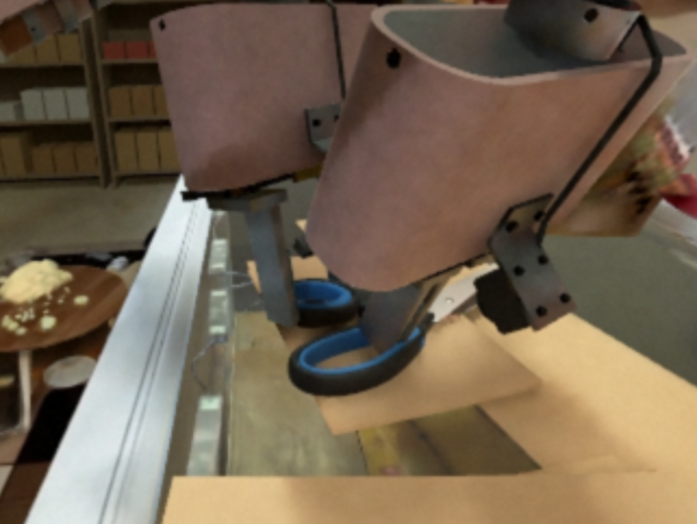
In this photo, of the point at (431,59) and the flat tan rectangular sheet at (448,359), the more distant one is the flat tan rectangular sheet at (448,359).
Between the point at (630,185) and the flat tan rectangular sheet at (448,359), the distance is 246 mm.
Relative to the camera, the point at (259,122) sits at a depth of 246 mm.
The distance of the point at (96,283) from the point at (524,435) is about 1966 mm.
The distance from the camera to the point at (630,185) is 441 mm.
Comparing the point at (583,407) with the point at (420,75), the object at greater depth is the point at (583,407).
